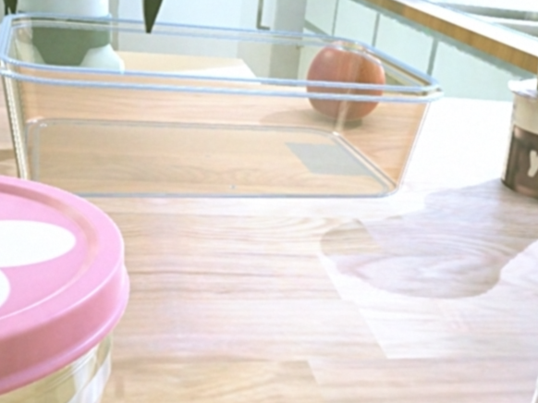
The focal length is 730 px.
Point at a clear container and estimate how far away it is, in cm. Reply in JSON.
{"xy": [193, 80], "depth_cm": 40.1}
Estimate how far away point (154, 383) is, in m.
0.27
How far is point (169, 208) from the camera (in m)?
0.42
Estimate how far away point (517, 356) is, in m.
0.32
